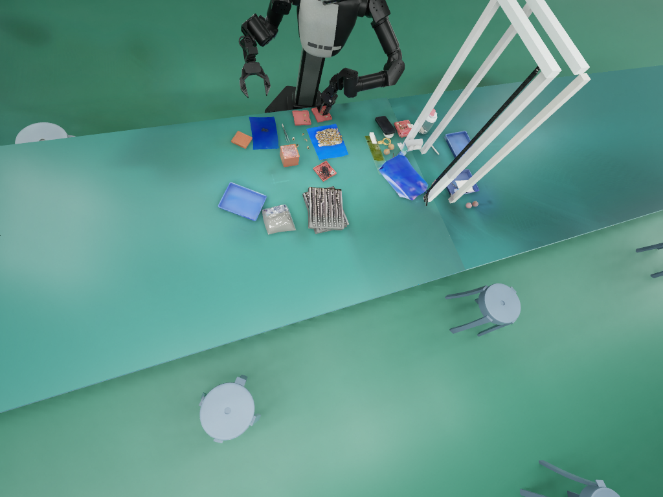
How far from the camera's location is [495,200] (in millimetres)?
2215

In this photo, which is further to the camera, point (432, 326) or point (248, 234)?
point (432, 326)

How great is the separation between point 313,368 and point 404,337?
0.703m

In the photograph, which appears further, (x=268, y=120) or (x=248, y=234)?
(x=268, y=120)

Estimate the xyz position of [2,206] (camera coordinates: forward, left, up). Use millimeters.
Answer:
(1614, 1497, 193)

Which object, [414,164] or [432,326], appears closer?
[414,164]

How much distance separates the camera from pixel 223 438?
1710mm

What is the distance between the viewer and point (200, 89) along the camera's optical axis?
2.959 m

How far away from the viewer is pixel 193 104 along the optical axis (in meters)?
2.894

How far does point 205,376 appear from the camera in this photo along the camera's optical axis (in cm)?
220.9

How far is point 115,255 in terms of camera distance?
1639mm

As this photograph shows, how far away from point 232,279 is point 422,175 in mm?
1280

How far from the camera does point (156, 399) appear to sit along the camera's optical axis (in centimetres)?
211.1

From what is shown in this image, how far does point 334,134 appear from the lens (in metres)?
2.138

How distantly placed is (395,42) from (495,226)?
118.6 cm

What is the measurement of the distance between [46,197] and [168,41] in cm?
209.0

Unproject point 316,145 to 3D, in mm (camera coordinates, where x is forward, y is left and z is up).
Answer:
(2089, 86, 604)

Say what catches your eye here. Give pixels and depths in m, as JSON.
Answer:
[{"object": "blue plastic bag", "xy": [402, 169], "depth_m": 2.141}, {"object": "blue bin", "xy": [245, 206], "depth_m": 1.858}, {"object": "blue sheet", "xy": [265, 133], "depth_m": 2.041}]
